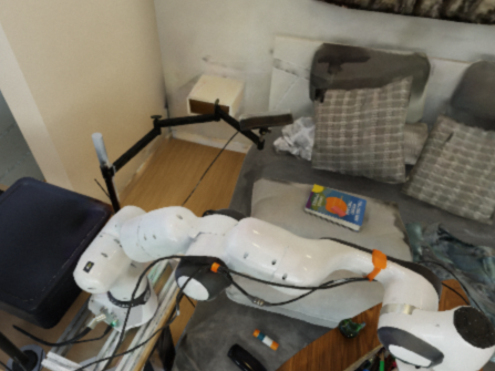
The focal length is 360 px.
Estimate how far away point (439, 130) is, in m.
1.939
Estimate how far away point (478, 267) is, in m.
1.656
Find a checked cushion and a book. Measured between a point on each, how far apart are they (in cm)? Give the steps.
Checked cushion: pixel (475, 176), depth ≈ 184.2 cm
Book: pixel (357, 208), depth ≈ 155.3 cm
Gap across the image ≈ 70.8 cm
Depth gap = 184.2 − 155.3 = 28.9 cm
Straight-line distance = √(gap across the image² + depth gap²) = √(70.8² + 28.9²) = 76.5 cm
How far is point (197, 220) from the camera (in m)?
0.785
